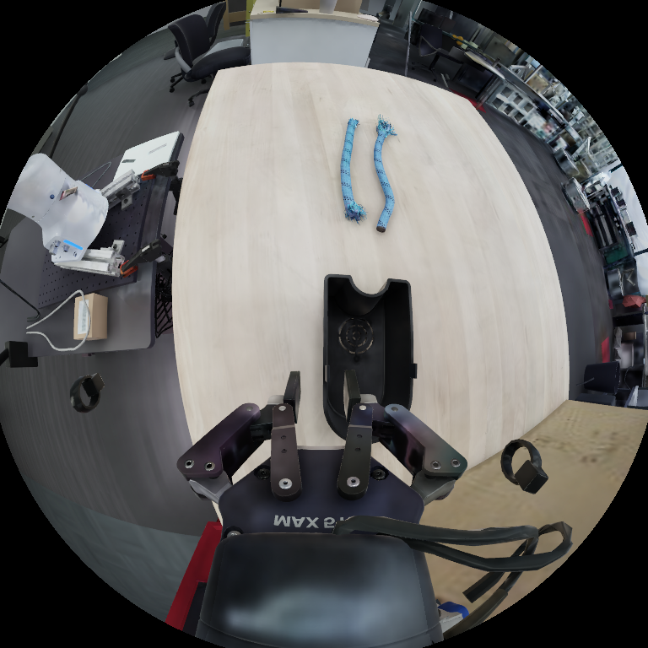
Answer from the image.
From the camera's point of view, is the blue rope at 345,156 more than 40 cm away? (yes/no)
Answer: no
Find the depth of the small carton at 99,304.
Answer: 32.9 cm
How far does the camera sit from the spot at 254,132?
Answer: 29.9 cm
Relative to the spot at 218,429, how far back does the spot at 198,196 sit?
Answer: 17.1 cm
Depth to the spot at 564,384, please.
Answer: 35.0 cm
